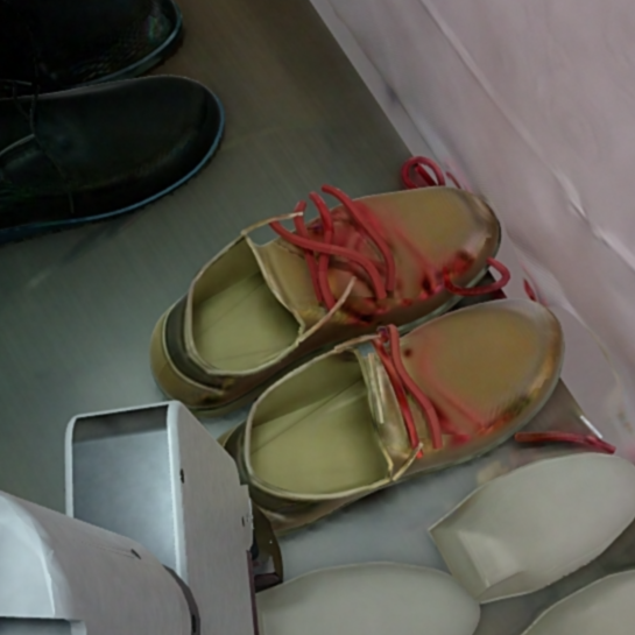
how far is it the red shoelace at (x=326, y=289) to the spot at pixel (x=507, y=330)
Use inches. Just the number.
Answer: 5.2
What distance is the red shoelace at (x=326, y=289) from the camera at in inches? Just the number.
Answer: 19.9
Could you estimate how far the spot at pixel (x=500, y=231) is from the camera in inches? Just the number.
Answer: 24.0
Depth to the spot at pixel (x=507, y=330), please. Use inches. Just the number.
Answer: 21.6
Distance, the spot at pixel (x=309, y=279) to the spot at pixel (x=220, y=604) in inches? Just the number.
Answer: 9.9
